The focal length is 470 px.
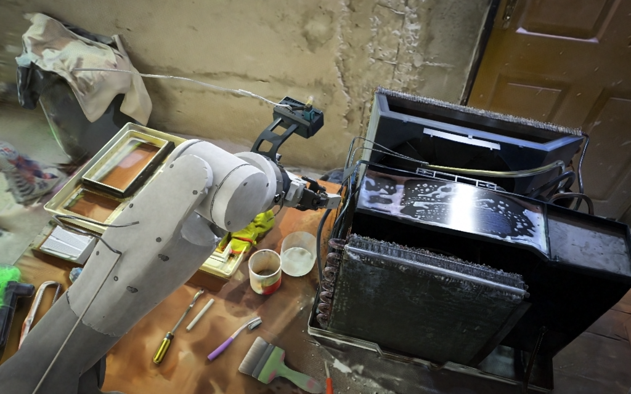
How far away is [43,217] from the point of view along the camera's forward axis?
216.4 centimetres

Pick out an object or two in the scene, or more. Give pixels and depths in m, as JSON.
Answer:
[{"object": "white rimmed cup", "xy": [260, 261], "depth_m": 1.135}, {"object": "green paint brush", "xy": [260, 352], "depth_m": 1.011}]

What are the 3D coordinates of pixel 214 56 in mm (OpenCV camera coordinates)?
(-441, -613, 2070)

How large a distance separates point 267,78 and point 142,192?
5.505ft

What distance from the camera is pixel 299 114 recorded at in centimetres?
64.1

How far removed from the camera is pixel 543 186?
985mm

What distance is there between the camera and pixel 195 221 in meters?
0.566

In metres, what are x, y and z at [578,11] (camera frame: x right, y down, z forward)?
(0.899, -0.634, 1.615)

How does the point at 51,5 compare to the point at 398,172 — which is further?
the point at 51,5

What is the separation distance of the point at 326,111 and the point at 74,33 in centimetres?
117.6

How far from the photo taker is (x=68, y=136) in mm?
2206

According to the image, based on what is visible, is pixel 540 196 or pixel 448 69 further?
pixel 448 69

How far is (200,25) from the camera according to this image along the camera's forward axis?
1.972m

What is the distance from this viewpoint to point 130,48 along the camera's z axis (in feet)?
6.996

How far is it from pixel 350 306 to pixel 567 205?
517mm

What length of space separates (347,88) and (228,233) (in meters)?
1.081

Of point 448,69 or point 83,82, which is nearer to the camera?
point 448,69

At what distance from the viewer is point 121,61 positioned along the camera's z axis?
2.079 meters
